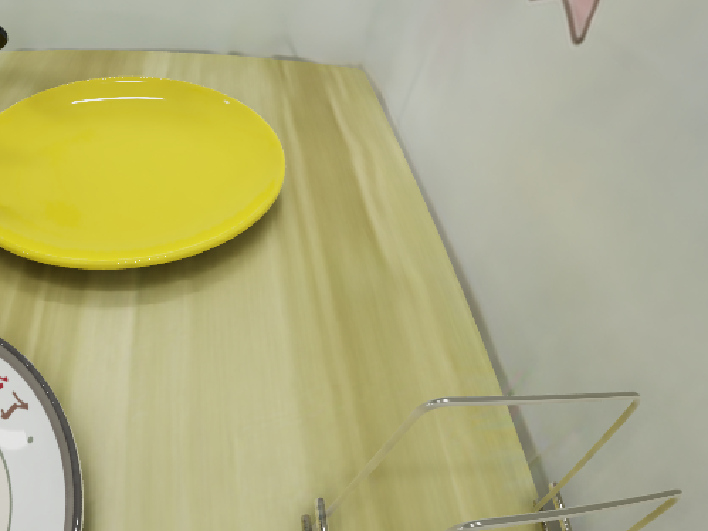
measured depth of the yellow plate at pixel (180, 141) (mm): 354
further back: the spot at pixel (51, 254) or the spot at pixel (423, 332): spot at pixel (423, 332)
the spot at pixel (107, 283) camera distance (mm): 263
viewer distance to the spot at pixel (362, 283) (mm): 306
the spot at pixel (319, 122) distance to camera (mm): 424
